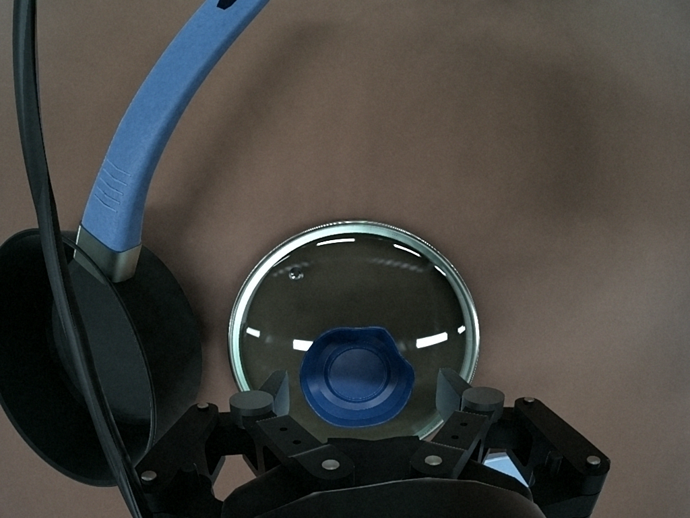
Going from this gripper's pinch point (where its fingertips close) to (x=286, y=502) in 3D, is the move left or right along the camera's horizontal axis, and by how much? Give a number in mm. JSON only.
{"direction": "left", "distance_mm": 24}

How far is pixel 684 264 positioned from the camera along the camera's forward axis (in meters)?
0.227

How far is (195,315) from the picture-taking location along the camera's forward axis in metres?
0.226

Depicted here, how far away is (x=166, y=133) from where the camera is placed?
0.132m

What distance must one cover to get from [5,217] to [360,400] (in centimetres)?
36.7

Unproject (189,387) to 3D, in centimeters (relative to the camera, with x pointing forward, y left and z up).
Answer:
(19.3, 9.9, -8.2)

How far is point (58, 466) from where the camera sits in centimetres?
14.9

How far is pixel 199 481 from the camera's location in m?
0.080

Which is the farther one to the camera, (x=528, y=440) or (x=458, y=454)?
(x=528, y=440)

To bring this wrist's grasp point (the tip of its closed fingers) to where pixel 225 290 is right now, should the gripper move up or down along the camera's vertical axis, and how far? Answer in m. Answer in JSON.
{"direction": "up", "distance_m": 0.046}

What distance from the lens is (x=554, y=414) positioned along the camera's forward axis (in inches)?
4.09

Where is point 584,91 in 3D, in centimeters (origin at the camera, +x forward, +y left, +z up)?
(22.0, -20.4, 14.3)

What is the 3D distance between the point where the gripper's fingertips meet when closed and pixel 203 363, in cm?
12.2

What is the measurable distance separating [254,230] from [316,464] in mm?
171

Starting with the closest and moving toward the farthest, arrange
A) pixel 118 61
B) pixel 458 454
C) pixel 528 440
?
pixel 458 454 < pixel 528 440 < pixel 118 61

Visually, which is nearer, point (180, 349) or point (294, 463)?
point (294, 463)

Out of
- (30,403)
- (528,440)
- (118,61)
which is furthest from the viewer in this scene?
(118,61)

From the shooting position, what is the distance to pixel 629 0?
214 mm

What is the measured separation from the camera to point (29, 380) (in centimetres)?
18.1

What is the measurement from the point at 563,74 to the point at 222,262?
309 mm

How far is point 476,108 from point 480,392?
0.631ft

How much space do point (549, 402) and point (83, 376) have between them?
0.298 meters

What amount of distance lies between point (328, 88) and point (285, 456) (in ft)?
0.722

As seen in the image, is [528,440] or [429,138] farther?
[429,138]

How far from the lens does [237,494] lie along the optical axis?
72mm

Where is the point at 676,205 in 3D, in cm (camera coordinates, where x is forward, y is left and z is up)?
(22.4, -32.6, 5.3)

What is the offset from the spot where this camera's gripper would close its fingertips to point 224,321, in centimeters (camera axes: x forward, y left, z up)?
(4.8, 9.3, 2.4)
